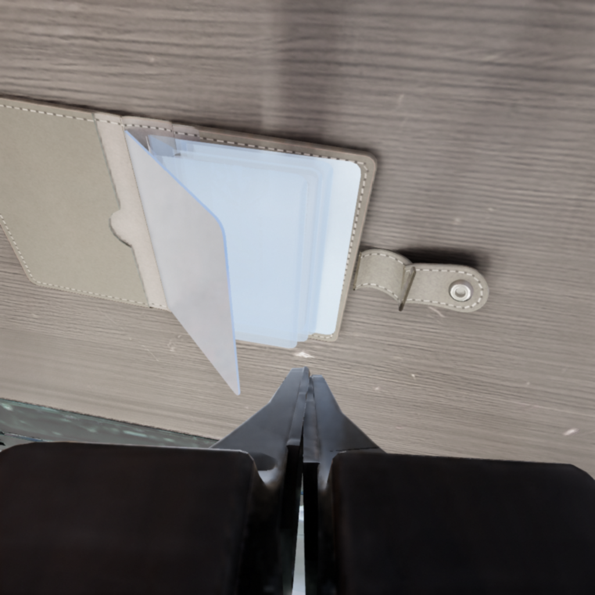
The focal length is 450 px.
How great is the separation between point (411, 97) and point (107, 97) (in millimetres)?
103

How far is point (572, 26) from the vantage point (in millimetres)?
120

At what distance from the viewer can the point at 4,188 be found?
194 mm

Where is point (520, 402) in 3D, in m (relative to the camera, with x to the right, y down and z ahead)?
(0.120, 0.057, 0.243)

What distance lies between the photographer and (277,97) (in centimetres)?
14.7

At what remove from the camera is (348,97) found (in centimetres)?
14.3

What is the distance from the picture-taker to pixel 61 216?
0.199 m

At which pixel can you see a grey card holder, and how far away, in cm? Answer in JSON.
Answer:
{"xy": [140, 211], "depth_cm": 18.9}

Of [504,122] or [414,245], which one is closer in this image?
[504,122]

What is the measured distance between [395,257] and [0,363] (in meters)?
0.288

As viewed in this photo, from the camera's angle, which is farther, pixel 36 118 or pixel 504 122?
pixel 36 118

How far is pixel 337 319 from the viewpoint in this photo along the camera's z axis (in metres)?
0.215

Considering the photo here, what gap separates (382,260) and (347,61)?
0.257ft

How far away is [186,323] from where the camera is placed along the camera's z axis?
0.703 ft

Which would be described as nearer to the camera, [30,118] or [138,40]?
[138,40]

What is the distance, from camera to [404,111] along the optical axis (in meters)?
0.143

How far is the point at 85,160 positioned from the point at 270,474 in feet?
0.514

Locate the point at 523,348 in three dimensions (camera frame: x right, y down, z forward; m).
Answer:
(0.106, 0.024, 0.212)
